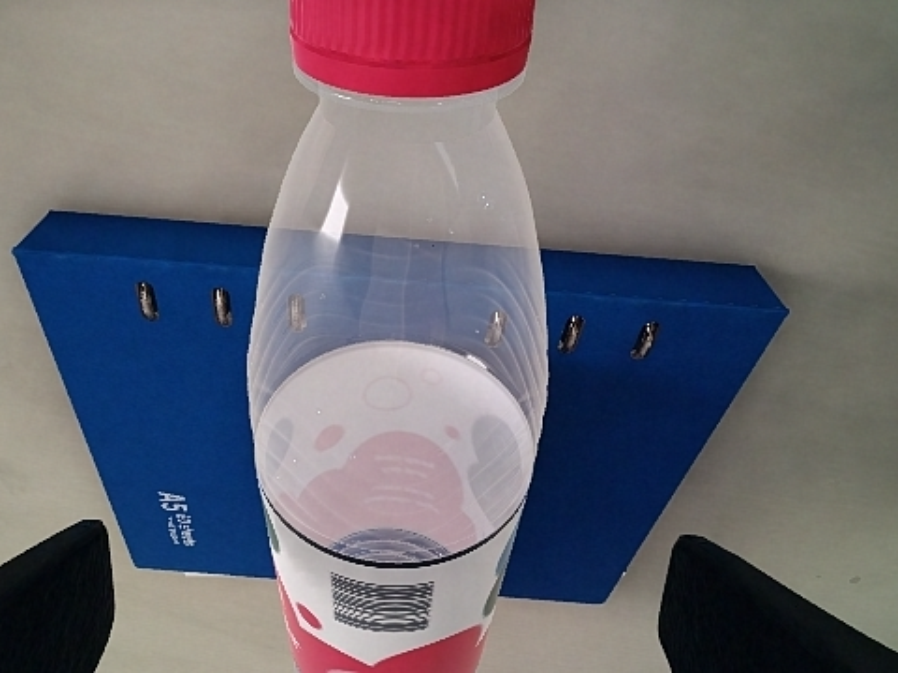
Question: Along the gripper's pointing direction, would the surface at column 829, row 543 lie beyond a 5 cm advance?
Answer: Yes

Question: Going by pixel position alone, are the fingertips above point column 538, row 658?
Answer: Yes

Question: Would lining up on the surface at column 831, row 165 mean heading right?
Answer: Yes

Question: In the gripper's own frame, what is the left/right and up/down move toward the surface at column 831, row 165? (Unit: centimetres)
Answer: right: 10.7; up: 7.3

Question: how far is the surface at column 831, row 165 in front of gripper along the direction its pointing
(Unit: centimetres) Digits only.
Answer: 5.8

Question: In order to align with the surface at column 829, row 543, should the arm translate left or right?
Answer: right

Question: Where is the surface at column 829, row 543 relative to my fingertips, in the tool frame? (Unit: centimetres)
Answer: right: 16.9; down: 6.7; forward: 11.5

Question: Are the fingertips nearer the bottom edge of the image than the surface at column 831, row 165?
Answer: Yes

